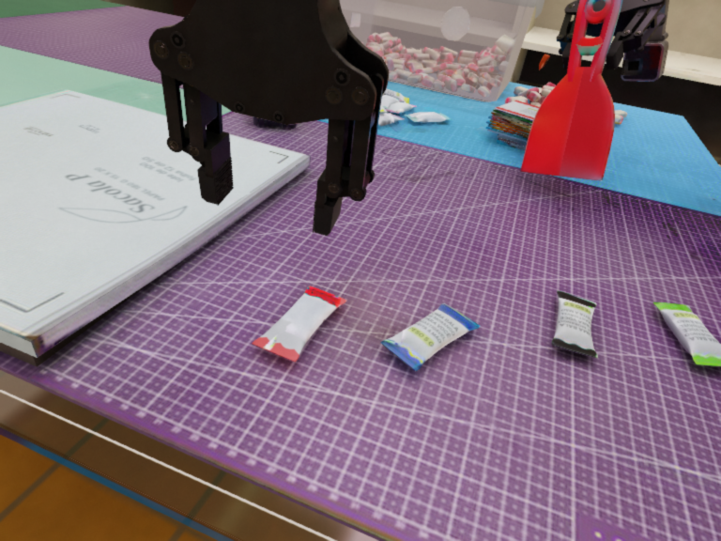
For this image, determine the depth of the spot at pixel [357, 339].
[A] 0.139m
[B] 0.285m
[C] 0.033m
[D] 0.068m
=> B
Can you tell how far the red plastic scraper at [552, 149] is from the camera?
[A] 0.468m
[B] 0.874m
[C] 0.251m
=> A
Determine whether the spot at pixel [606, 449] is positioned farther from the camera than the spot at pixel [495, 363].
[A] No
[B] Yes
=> A
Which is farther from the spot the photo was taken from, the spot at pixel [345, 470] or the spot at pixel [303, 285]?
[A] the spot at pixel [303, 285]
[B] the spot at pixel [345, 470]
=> A
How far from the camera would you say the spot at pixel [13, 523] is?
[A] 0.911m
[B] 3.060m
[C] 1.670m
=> A
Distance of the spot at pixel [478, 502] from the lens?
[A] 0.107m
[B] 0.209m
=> B
